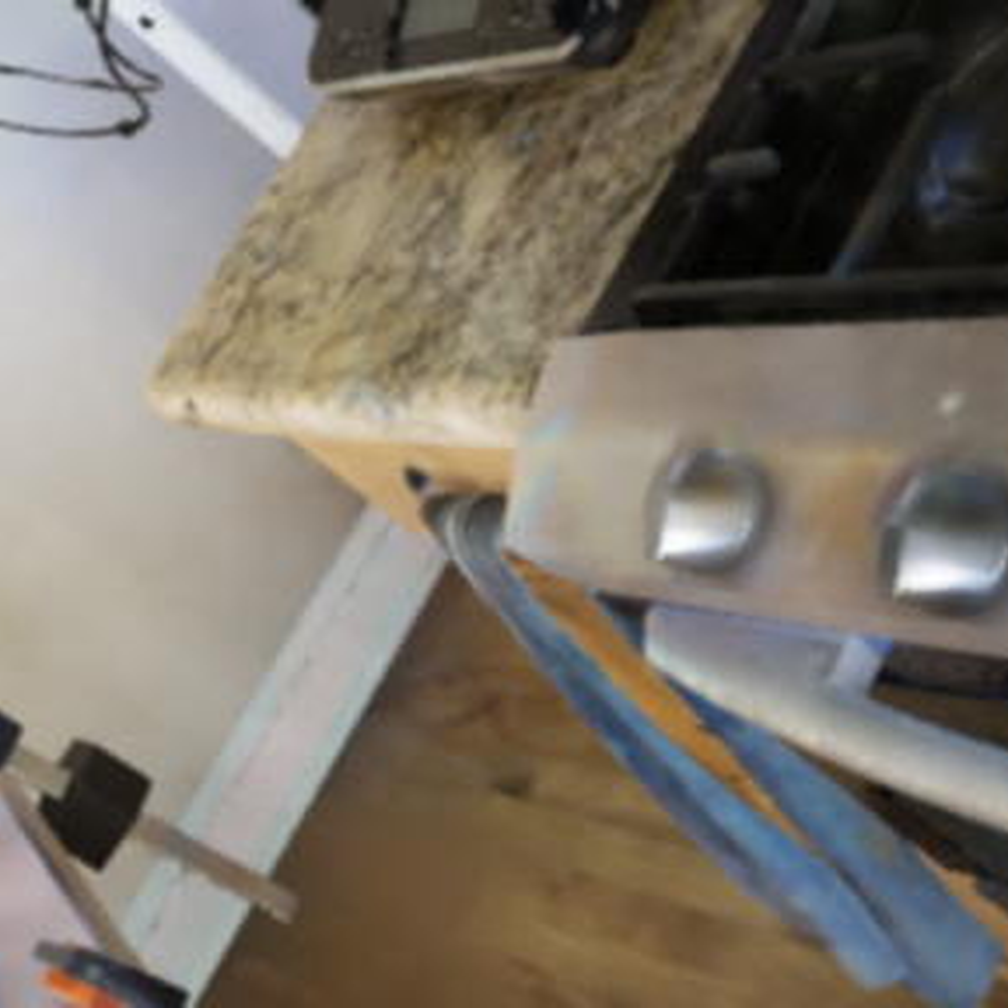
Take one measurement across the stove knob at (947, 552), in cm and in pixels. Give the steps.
Actual span ≈ 4.7 cm
Edge pixels: (928, 612), (975, 472)
Span in pixels = √((975 − 928)² + (612 − 472)²) = 148 px
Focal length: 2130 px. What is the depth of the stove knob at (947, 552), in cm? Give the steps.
Depth = focal length × actual span ÷ span in pixels = 2130 × 4.7 ÷ 148 = 67.6 cm
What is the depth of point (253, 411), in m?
1.168
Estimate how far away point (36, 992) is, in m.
1.015
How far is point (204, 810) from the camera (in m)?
2.586
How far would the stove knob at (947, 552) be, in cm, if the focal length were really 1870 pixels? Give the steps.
Depth = focal length × actual span ÷ span in pixels = 1870 × 4.7 ÷ 148 = 59.4 cm
